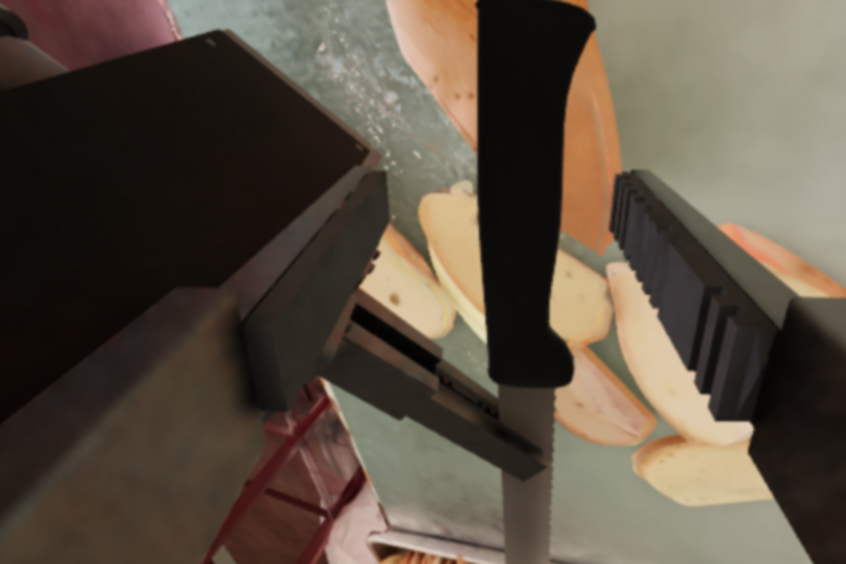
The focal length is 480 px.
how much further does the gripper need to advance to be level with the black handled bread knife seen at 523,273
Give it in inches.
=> 1.0
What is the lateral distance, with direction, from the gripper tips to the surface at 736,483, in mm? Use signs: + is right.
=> 175
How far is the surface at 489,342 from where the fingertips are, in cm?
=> 6.7
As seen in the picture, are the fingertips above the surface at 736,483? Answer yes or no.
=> Yes.
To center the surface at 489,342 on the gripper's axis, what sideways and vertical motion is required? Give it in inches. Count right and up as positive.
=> -0.1, -2.3
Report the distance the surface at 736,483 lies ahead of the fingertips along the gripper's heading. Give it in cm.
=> 16.1
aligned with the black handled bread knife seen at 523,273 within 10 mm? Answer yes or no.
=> No.
